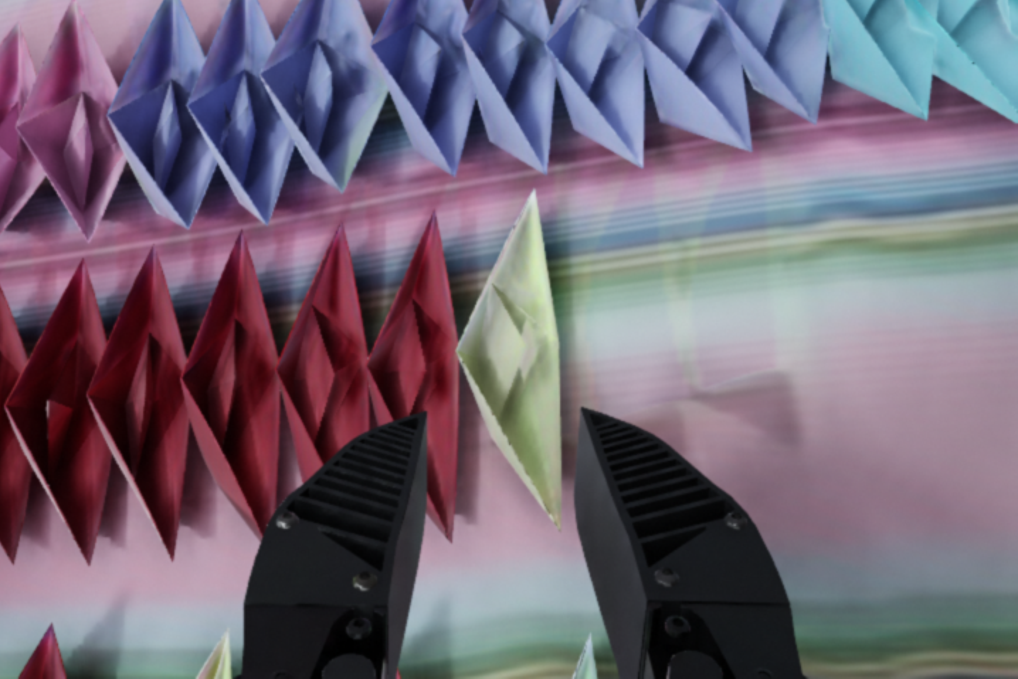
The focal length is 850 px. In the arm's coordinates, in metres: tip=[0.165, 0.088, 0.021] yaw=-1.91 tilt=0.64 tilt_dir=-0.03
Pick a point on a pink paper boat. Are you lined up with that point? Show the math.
Pink paper boat: pixel (88, 153)
Going straight down, the gripper lands at: (530, 466)
Gap right in the image ≈ -0.148 m
Gap up in the image ≈ 0.104 m
Image right, in the arm's axes = (cos(yaw), sin(yaw)) = (cos(-1.91), sin(-1.91)) = (-0.333, -0.943)
Image up, in the arm's axes = (-sin(yaw), cos(yaw)) = (0.943, -0.333)
Move = gap right · image right + gap up · image up = -0.148 · (-0.333, -0.943) + 0.104 · (0.943, -0.333) = (0.147, 0.105) m
New position = tip + move = (0.165, 0.088) + (0.147, 0.105) = (0.312, 0.193) m
Length of the move = √(0.147² + 0.105²) = 0.181 m
Lined up (within 0.02 m)? 0.181 ≥ 0.02, so no
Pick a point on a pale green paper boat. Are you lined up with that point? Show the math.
Pale green paper boat: pixel (504, 362)
Going straight down, the gripper lands at: (530, 466)
Gap right in the image ≈ -0.007 m
Gap up in the image ≈ 0.028 m
Image right, in the arm's axes = (cos(yaw), sin(yaw)) = (cos(-1.91), sin(-1.91)) = (-0.333, -0.943)
Image up, in the arm's axes = (-sin(yaw), cos(yaw)) = (0.943, -0.333)
Move = gap right · image right + gap up · image up = -0.007 · (-0.333, -0.943) + 0.028 · (0.943, -0.333) = (0.029, -0.003) m
New position = tip + move = (0.165, 0.088) + (0.029, -0.003) = (0.194, 0.085) m
Length of the move = √(0.029² + (-0.003)²) = 0.029 m
Lined up (within 0.02 m)? 0.029 ≥ 0.02, so no
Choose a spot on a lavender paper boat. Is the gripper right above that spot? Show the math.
Lavender paper boat: pixel (681, 65)
Going straight down, the gripper lands at: (530, 466)
Gap right in the image ≈ 0.046 m
Gap up in the image ≈ 0.112 m
Image right, in the arm's axes = (cos(yaw), sin(yaw)) = (cos(-1.91), sin(-1.91)) = (-0.333, -0.943)
Image up, in the arm's axes = (-sin(yaw), cos(yaw)) = (0.943, -0.333)
Move = gap right · image right + gap up · image up = 0.046 · (-0.333, -0.943) + 0.112 · (0.943, -0.333) = (0.090, -0.081) m
New position = tip + move = (0.165, 0.088) + (0.090, -0.081) = (0.255, 0.007) m
Length of the move = √(0.090² + (-0.081)²) = 0.121 m
Lined up (within 0.02 m)? 0.121 ≥ 0.02, so no
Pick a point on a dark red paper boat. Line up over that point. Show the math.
Dark red paper boat: pixel (244, 431)
Going straight down, the gripper lands at: (530, 466)
Gap right in the image ≈ -0.089 m
Gap up in the image ≈ 0.012 m
Image right, in the arm's axes = (cos(yaw), sin(yaw)) = (cos(-1.91), sin(-1.91)) = (-0.333, -0.943)
Image up, in the arm's axes = (-sin(yaw), cos(yaw)) = (0.943, -0.333)
Move = gap right · image right + gap up · image up = -0.089 · (-0.333, -0.943) + 0.012 · (0.943, -0.333) = (0.041, 0.080) m
New position = tip + move = (0.165, 0.088) + (0.041, 0.080) = (0.206, 0.168) m
Length of the move = √(0.041² + 0.080²) = 0.090 m
Lined up before the move (within 0.02 m)? 0.090 ≥ 0.02, so no
